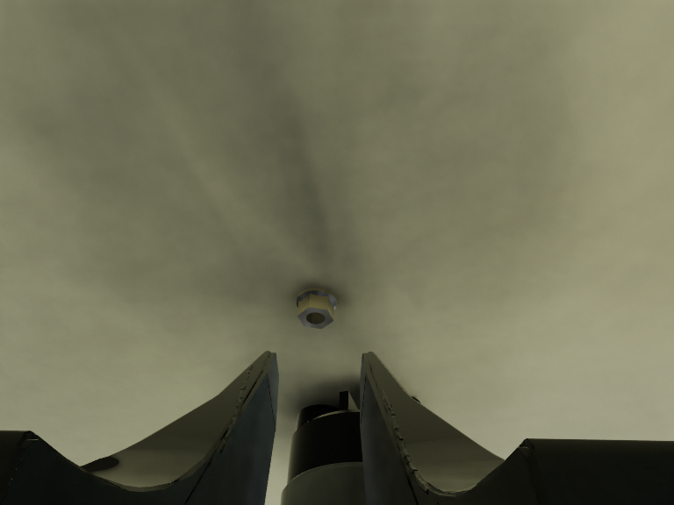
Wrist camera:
the flange nut at pixel x=323, y=303 range from camera: 6 inches
camera range to pixel x=17, y=81: 5 inches
estimated depth of pixel x=53, y=172: 5 inches
pixel x=622, y=83 to the flange nut at pixel x=323, y=303 straight line: 3 inches
pixel x=622, y=83 depth value: 5 inches
further back: pixel x=512, y=13 or pixel x=89, y=189: pixel x=89, y=189
